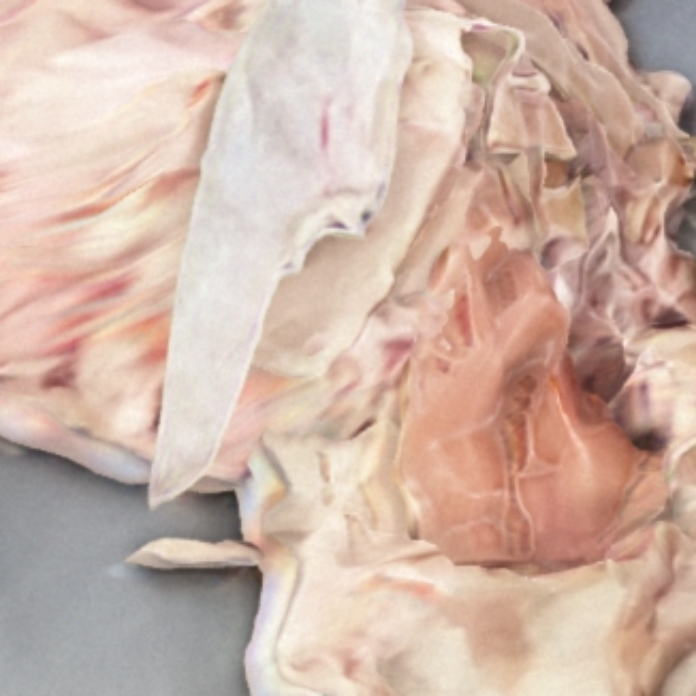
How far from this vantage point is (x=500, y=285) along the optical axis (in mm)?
1065

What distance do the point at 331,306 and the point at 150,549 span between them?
125 millimetres

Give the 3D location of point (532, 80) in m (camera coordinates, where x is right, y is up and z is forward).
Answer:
(0.077, 0.111, 1.065)

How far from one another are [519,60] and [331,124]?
0.315 ft

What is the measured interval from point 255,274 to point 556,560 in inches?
6.71

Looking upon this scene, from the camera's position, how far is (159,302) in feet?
3.444

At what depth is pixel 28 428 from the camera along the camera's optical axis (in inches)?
43.20

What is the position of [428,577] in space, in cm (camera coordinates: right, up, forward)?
(3.1, -9.0, 101.1)

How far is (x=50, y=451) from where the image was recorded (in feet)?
3.619

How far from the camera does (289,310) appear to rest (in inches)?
40.97

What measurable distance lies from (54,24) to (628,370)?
287 mm

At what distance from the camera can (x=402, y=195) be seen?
1.042 m

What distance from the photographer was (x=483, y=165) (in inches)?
41.33

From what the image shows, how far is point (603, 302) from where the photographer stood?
1.086 meters
